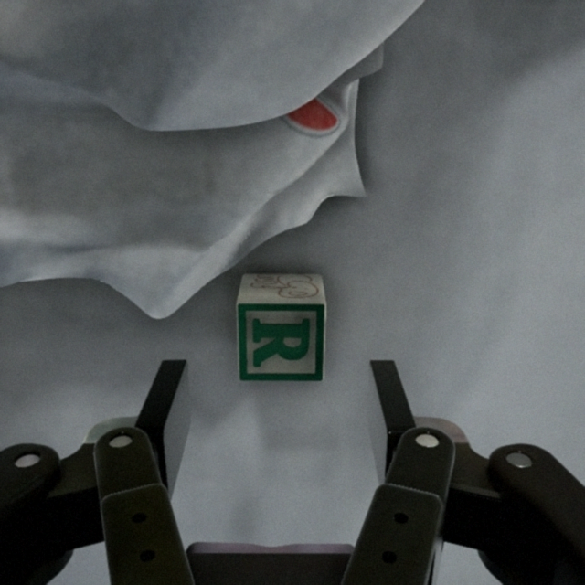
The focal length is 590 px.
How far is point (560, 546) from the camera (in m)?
0.106
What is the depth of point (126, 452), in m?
0.124
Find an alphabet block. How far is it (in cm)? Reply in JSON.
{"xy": [277, 352], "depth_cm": 20.3}
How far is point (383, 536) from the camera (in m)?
0.097
